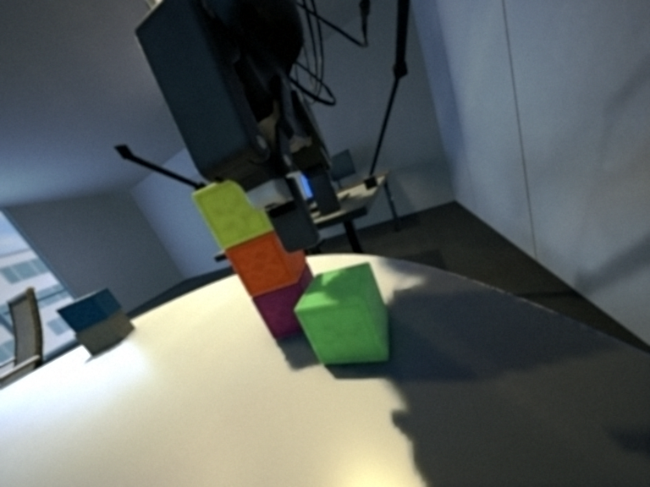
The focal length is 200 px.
In camera coordinates, the dark blue cube at [96, 306] has a depth of 0.38 m.
Between the green cube at [330, 302] and the spot at pixel [504, 106], the distance is 1.53 m.
In the real scene, the gray cube at [112, 326] and the orange cube at [260, 276] are separated by 0.43 m, point to point.
In terms of distance to the camera, between the green cube at [330, 302] and the spot at pixel [557, 185] the larger belongs to the spot at pixel [557, 185].
Along the optical axis, the orange cube at [260, 276] is offset behind the spot at pixel [428, 467] by 0.10 m.
In this image, the depth of the gray cube at [112, 326] is roughly 0.39 m.
